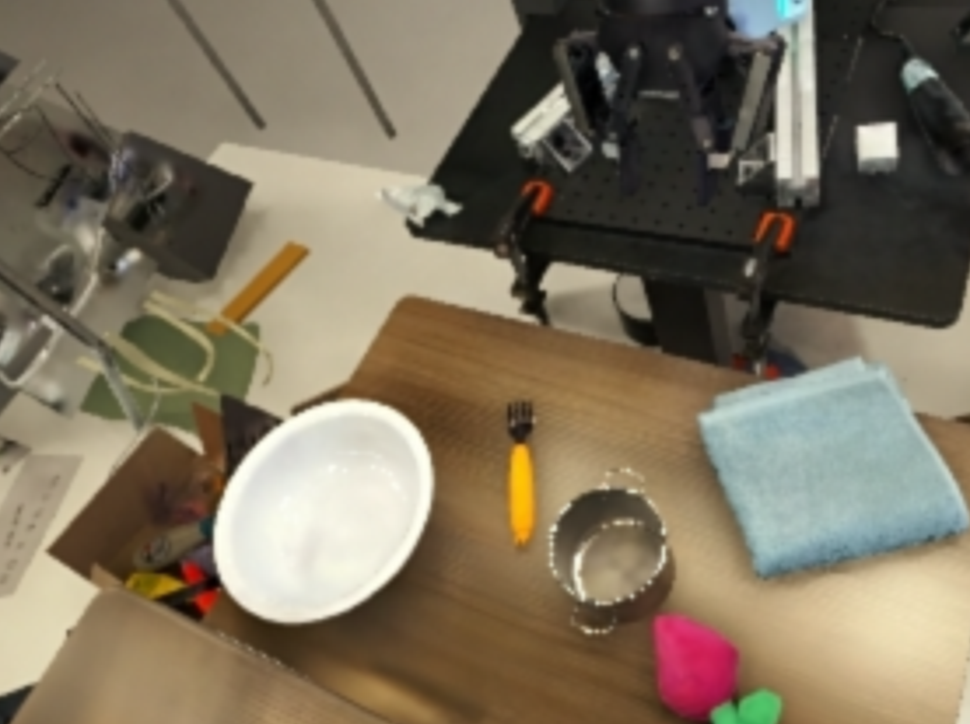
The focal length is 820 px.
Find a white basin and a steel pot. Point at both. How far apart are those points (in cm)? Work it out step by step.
White basin: at (288, 550), depth ≈ 78.4 cm
Steel pot: at (632, 575), depth ≈ 69.8 cm
Offset in the image plane ≈ 31.9 cm
Depth offset = 78.4 - 69.8 = 8.6 cm
Straight-line distance = √(offset in the image plane² + depth offset²) = √(31.9² + 8.6²) = 33.0 cm
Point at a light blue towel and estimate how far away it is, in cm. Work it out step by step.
Location: (831, 424)
Edges: (726, 496), (927, 439)
Size in pixels = √((927 - 726)² + (496 - 439)²) = 209 px
Physical size ≈ 17.0 cm
Depth = focal length · physical size / size in pixels = 820 · 17.0 / 209 = 66.7 cm
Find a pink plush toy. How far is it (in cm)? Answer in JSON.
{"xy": [695, 676], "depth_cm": 60.3}
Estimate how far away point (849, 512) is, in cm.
65.0
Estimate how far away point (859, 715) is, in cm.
60.0
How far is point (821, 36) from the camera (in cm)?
94.7
